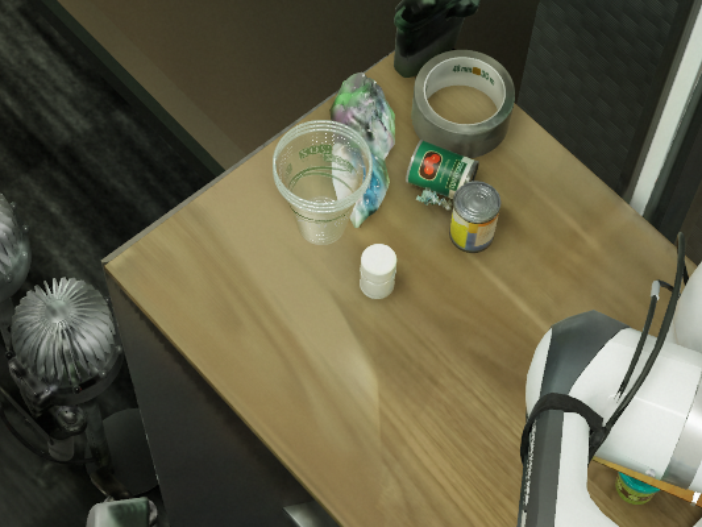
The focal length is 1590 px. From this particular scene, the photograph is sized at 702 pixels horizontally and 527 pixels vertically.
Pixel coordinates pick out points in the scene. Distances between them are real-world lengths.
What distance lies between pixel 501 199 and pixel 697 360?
55.7 cm

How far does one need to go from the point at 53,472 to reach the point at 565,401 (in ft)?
5.55

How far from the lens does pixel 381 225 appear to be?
1.62 meters

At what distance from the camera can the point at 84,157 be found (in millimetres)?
2896

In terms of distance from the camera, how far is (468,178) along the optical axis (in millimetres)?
1599

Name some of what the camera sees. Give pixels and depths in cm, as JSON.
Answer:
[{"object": "green can", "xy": [432, 171], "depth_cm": 160.6}, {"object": "clear plastic cup", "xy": [329, 170], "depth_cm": 158.4}, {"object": "tin can", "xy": [474, 237], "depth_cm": 158.1}, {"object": "black holder", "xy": [411, 55], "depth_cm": 166.7}]

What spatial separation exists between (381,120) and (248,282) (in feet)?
0.71

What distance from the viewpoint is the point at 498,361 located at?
1.55 m

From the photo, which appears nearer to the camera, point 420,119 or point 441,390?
point 441,390

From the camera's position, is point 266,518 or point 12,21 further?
point 12,21

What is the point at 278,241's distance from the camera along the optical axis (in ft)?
5.28

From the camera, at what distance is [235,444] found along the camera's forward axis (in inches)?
82.17

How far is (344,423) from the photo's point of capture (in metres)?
1.52

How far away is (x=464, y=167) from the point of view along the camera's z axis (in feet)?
5.26

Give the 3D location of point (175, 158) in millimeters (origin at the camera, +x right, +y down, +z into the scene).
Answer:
(-320, -191, 2900)

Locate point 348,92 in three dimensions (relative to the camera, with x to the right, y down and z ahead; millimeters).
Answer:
(-3, -178, 1653)

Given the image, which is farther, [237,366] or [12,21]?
[12,21]

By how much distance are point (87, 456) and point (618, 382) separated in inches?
65.38
